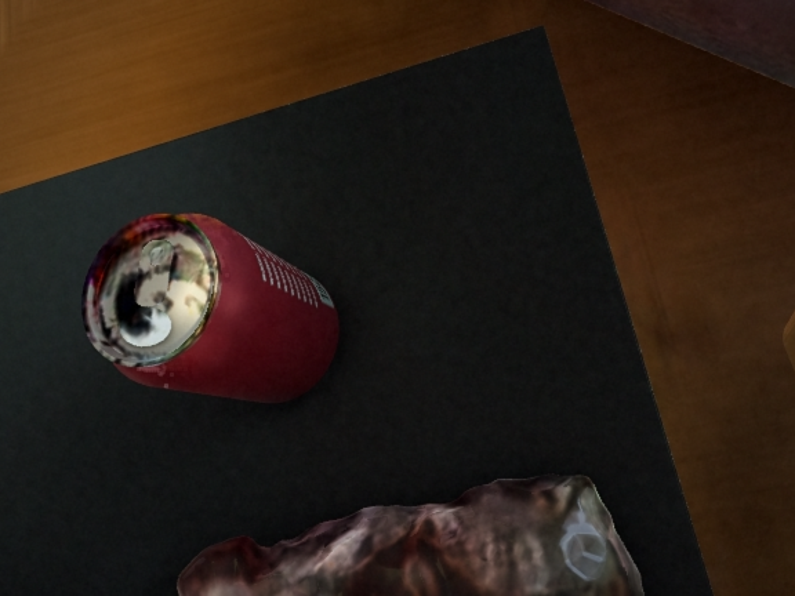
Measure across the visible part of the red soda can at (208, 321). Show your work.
True size ≈ 6.7 cm
Edge pixels: (198, 393), (223, 223)
Size in the image = √((223 − 198)² + (393 − 223)²) = 172 px
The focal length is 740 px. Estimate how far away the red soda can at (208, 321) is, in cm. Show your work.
Depth = focal length × true size ÷ size in the image = 740 × 6.7 ÷ 172 = 28.8 cm
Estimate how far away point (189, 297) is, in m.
0.264
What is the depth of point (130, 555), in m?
0.372
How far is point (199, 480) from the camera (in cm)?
37.4
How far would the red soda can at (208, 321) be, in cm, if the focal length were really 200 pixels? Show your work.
Depth = focal length × true size ÷ size in the image = 200 × 6.7 ÷ 172 = 7.8 cm
